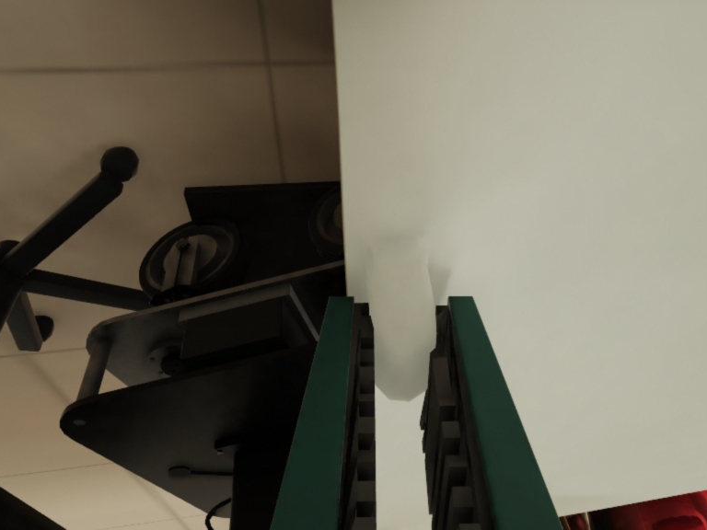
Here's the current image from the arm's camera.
[INFO] 3D distance between the office chair at column 5, row 292 and the spot at column 129, row 151 (cm): 27.3
[INFO] distance from camera to the spot at column 487, row 139 (cm): 6.3
[INFO] depth to the spot at column 631, row 177 (cm): 7.5
[INFO] distance the spot at column 487, row 139 to the spot at column 631, row 177 (cm): 3.0
